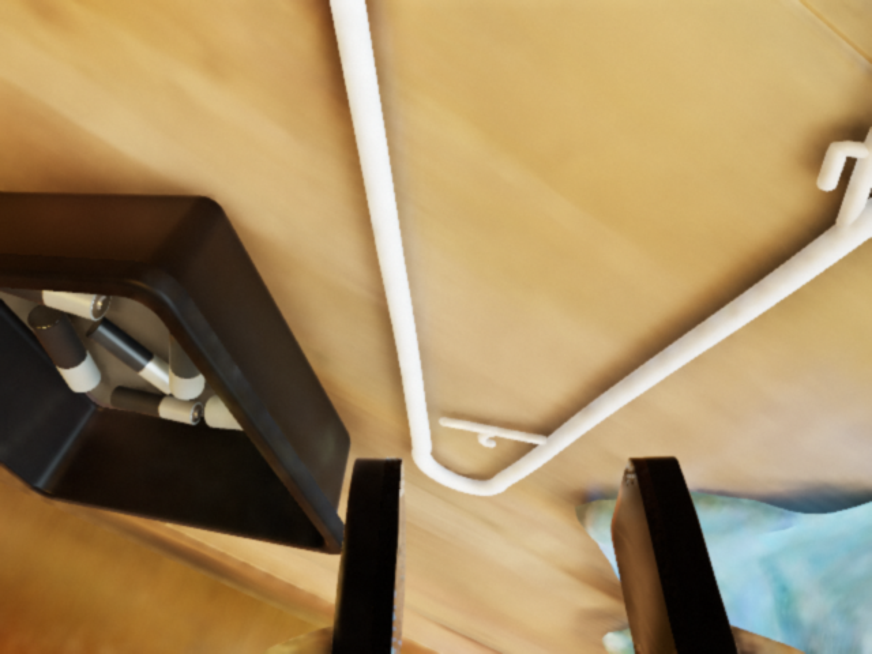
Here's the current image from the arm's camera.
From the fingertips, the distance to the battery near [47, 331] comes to 263 mm.
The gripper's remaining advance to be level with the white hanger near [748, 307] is 85 mm.
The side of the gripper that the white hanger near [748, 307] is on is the right.
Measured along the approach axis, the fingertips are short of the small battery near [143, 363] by 156 mm.
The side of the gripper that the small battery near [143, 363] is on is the left.
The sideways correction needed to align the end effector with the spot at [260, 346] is 71 mm to the left.
